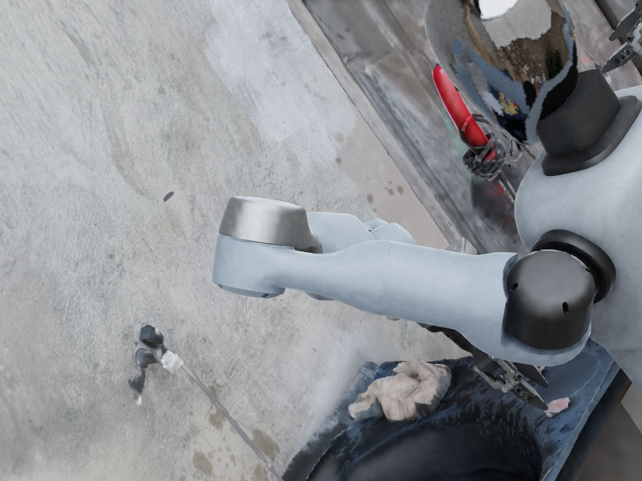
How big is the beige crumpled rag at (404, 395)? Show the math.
Real span ~ 13.1 cm
Edge pixels: (375, 416), (447, 366)
Apparent span = sqrt((447 - 375)**2 + (416 - 366)**2) = 88 px
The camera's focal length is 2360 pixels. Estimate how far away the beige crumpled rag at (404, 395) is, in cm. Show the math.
Depth = focal length * real span / apparent span = 2360 * 13.1 / 88 = 351.3 cm
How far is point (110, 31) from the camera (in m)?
3.283
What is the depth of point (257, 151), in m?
3.450
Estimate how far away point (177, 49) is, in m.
3.367
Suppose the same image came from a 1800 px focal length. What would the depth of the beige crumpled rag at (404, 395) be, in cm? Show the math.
Depth = focal length * real span / apparent span = 1800 * 13.1 / 88 = 268.0 cm
